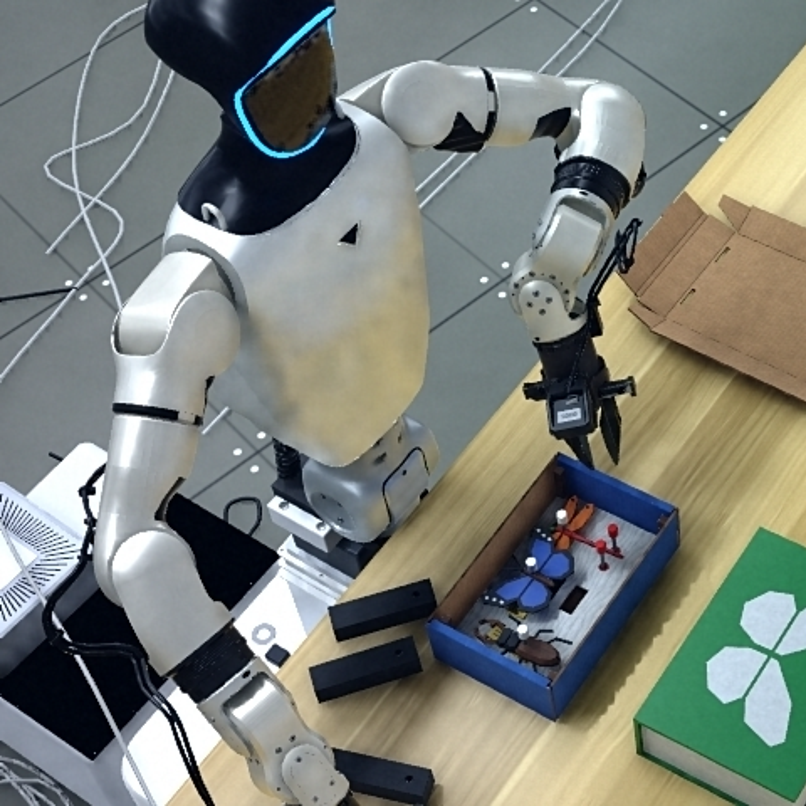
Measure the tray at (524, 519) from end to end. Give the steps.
Physical size: about 22.3 cm
Endpoints: (482, 683), (624, 482)
Apparent size = sqrt((624 - 482)^2 + (683 - 482)^2) = 246 px
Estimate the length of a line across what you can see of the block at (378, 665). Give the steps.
Physical size: about 9.6 cm
Endpoints: (312, 686), (417, 653)
Apparent size = sqrt((417 - 312)^2 + (686 - 653)^2) = 110 px
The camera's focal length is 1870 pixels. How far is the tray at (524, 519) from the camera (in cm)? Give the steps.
Depth = focal length * physical size / apparent size = 1870 * 22.3 / 246 = 169.5 cm
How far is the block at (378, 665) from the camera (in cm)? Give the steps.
Depth = focal length * physical size / apparent size = 1870 * 9.6 / 110 = 163.2 cm
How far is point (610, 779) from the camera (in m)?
1.585
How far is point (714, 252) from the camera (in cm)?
194.2
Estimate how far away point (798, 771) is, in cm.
150.6
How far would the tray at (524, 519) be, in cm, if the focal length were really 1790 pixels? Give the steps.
Depth = focal length * physical size / apparent size = 1790 * 22.3 / 246 = 162.3 cm
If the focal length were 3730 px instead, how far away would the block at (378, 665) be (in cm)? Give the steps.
Depth = focal length * physical size / apparent size = 3730 * 9.6 / 110 = 325.5 cm
